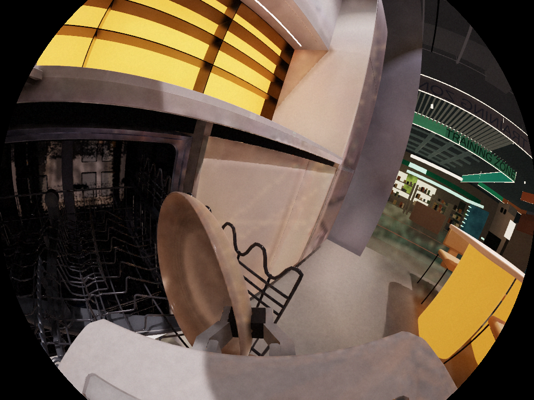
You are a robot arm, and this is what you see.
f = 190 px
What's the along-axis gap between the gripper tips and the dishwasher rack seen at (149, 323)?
5.6cm

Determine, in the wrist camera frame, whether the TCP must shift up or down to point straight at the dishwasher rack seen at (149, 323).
Down

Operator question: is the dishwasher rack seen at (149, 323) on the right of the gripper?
No

